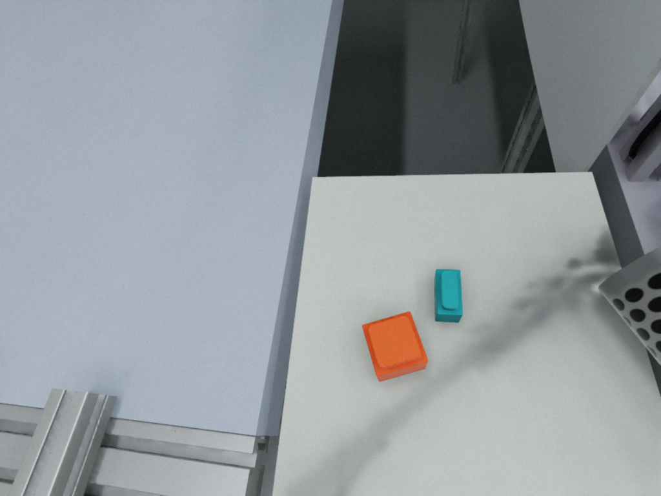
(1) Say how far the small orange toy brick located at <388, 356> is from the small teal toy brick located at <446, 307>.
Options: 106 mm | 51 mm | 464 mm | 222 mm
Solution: 51 mm
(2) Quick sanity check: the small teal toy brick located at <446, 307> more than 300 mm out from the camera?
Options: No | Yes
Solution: No
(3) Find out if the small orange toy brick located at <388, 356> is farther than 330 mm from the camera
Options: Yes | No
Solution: No
